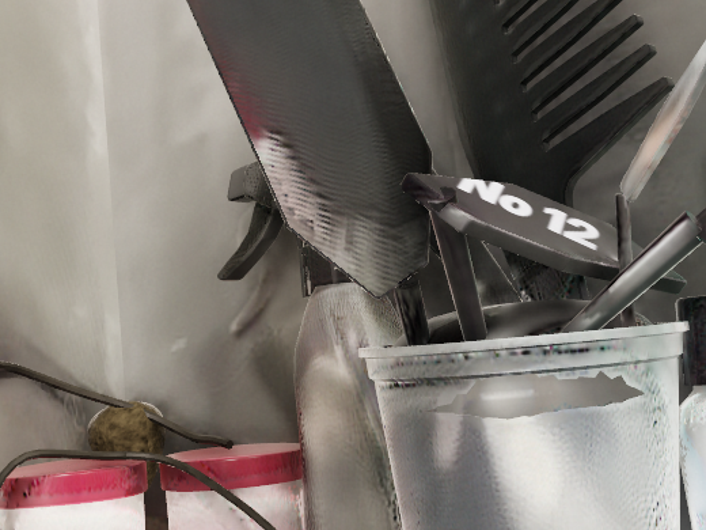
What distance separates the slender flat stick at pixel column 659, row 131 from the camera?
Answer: about 29.4 cm
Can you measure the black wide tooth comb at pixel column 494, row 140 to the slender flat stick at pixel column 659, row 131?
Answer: about 10.1 cm
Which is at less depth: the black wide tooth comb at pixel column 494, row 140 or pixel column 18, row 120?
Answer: the black wide tooth comb at pixel column 494, row 140
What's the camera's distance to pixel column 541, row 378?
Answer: about 30.4 cm
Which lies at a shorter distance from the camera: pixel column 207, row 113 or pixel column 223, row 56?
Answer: pixel column 223, row 56
